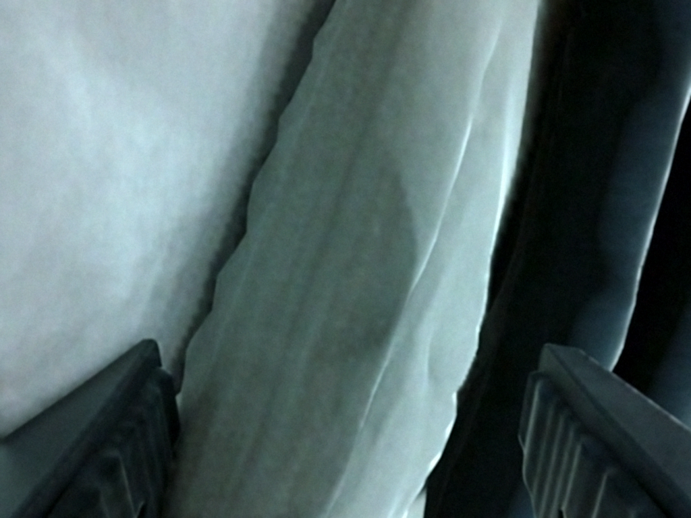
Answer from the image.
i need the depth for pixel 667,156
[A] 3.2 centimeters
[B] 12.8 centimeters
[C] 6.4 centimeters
B
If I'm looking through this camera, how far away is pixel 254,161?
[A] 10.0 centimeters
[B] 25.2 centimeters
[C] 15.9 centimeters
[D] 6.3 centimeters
A
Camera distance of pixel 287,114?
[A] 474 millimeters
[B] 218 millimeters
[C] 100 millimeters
C
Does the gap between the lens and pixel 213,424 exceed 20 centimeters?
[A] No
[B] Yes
A
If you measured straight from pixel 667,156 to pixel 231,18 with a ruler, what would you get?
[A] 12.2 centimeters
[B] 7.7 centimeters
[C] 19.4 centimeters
B
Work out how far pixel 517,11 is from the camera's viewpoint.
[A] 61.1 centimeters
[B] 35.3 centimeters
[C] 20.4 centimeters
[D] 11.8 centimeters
D
